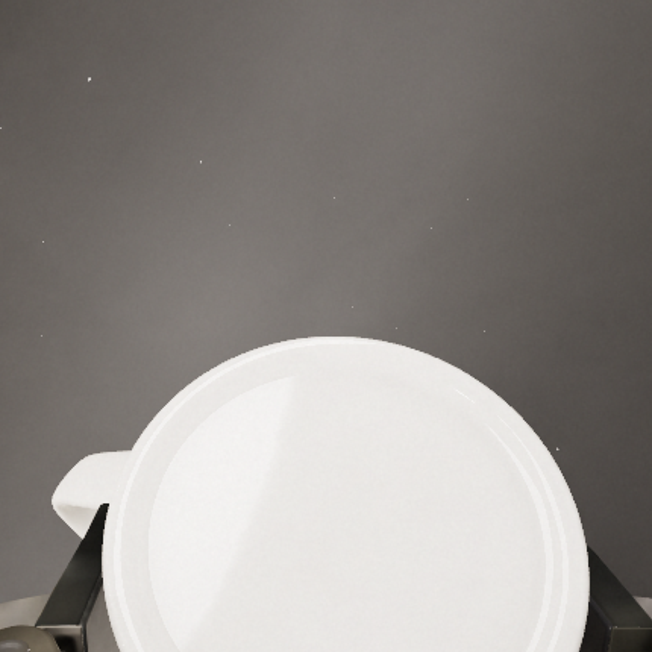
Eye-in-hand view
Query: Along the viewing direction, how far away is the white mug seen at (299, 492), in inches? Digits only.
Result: 3.7
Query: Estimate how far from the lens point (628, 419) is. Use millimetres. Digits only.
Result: 270
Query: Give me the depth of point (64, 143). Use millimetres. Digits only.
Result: 318
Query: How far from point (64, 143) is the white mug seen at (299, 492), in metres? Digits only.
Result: 0.278
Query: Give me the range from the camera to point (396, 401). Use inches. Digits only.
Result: 4.1
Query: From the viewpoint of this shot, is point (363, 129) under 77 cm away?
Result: yes
